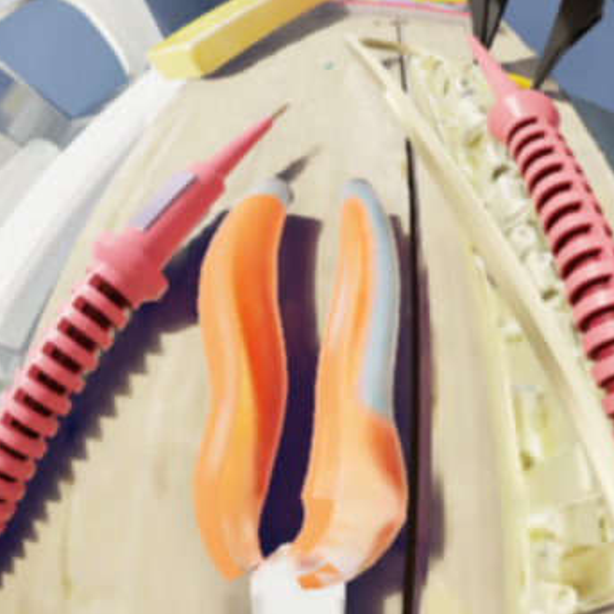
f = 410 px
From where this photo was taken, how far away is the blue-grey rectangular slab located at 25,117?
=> 30.4 cm
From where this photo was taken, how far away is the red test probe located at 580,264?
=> 9.5 cm
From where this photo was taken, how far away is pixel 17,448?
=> 9.4 cm
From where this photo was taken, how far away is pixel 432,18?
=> 29.1 cm
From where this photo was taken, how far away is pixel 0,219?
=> 23.7 cm
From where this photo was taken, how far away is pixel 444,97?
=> 20.1 cm
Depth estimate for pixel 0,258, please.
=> 20.9 cm
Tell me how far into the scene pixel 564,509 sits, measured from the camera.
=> 8.6 cm
